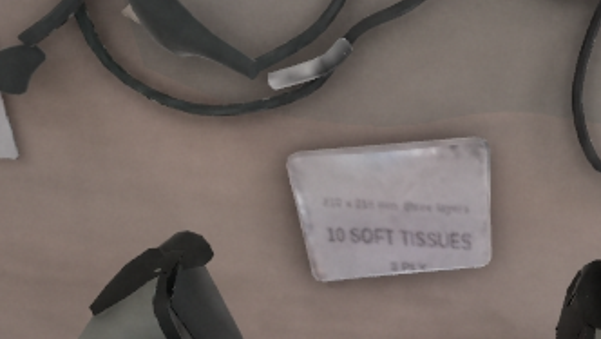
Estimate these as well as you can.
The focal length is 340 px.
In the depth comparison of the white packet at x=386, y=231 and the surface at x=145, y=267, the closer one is the surface at x=145, y=267.
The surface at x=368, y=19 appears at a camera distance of 14.6 cm.
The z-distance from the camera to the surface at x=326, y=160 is 15.6 cm.
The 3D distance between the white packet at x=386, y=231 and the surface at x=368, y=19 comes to 9.0 cm.
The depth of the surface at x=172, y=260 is 9.6 cm.
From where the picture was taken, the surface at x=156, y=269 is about 9.4 cm away.
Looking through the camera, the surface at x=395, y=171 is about 14.7 cm away.
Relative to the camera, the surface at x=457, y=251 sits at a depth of 14.5 cm.
